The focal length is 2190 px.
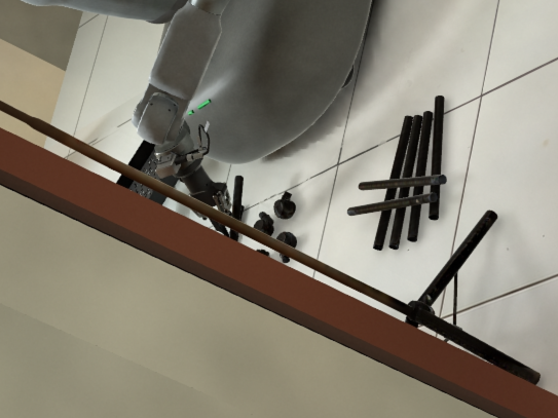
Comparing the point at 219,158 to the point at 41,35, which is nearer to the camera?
the point at 219,158

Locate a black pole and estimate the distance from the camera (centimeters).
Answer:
(238, 195), 449.5 centimeters

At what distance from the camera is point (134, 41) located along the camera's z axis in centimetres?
559.4

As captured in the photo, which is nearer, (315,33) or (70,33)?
(315,33)

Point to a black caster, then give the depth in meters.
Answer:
(280,207), 4.433 meters

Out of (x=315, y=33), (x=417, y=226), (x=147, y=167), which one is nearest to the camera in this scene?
(x=417, y=226)

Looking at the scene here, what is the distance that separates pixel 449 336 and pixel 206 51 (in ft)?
3.088

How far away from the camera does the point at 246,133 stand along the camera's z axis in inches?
176.04

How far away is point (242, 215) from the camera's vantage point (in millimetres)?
4633

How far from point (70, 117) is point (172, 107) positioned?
4.907 ft

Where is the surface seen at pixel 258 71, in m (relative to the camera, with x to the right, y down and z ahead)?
(-0.041, -0.273, 4.346)

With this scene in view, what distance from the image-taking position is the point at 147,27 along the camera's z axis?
18.233ft

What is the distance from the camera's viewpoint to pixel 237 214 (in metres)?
4.470

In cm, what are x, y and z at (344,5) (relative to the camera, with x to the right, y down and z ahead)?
(13.2, -40.8, 439.3)

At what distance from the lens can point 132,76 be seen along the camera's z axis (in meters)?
5.506

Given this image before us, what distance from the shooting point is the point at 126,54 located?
559.8cm

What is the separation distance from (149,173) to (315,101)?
2.809 feet

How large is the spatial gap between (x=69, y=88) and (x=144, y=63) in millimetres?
441

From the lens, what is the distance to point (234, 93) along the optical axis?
14.394ft
